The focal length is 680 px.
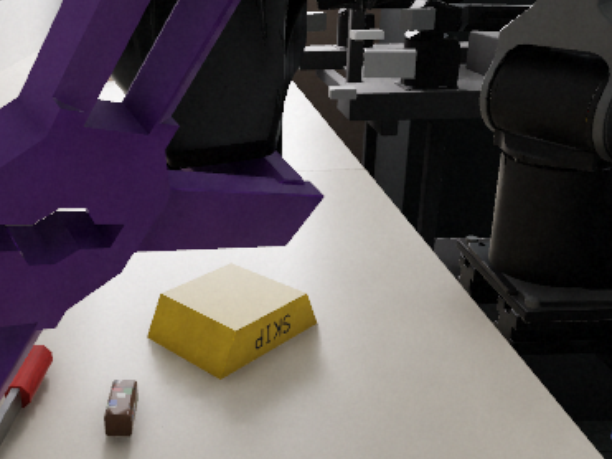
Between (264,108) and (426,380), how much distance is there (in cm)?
34.6

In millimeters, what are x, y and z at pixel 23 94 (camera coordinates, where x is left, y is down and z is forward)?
(34, -16, 75)

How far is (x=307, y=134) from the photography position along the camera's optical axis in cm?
102.5

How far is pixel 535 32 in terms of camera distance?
18.46 inches

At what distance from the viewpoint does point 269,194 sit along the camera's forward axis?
122mm

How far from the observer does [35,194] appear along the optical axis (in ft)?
0.256

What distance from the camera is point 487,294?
0.561 m

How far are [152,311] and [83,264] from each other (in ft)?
1.375

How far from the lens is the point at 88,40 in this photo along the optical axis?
0.069 m

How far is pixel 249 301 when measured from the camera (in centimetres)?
46.3

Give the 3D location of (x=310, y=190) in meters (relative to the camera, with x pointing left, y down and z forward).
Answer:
(0.000, -0.008, 0.135)

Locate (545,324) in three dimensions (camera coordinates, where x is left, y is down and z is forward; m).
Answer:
(-0.150, 0.060, 0.491)

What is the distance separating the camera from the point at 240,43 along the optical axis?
136 mm

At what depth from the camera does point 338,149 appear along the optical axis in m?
0.950
